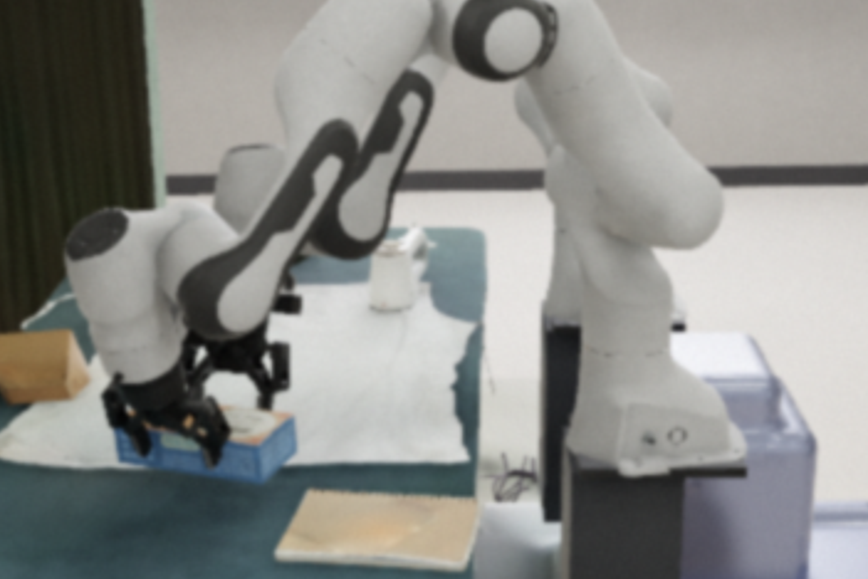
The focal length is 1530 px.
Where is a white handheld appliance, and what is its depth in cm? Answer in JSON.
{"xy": [387, 265], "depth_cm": 242.4}
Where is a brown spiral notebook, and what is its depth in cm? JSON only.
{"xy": [374, 533], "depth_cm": 173.3}
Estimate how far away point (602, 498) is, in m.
1.902
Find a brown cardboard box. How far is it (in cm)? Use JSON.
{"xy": [55, 364], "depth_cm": 214.8}
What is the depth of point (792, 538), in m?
2.130
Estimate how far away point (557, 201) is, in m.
1.881
